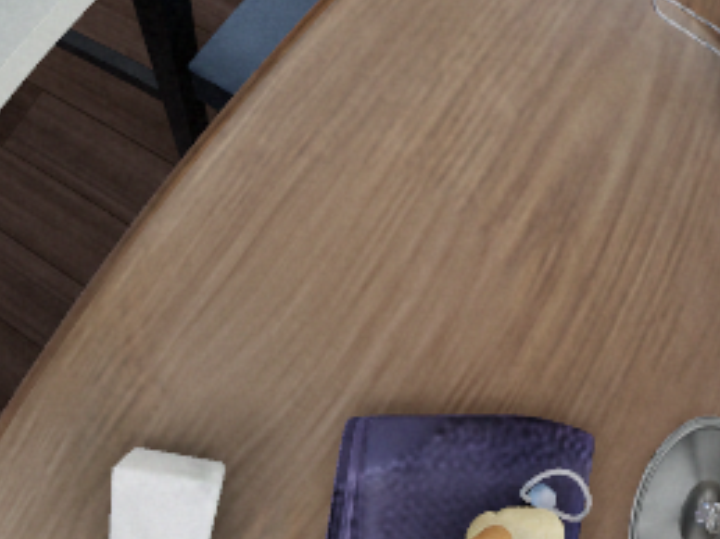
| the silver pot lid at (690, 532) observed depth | 8.8 inches. |
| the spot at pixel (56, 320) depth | 32.0 inches. |
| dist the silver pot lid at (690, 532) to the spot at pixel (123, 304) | 10.4 inches. |
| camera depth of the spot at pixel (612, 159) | 9.8 inches. |
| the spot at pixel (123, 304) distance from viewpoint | 7.7 inches. |
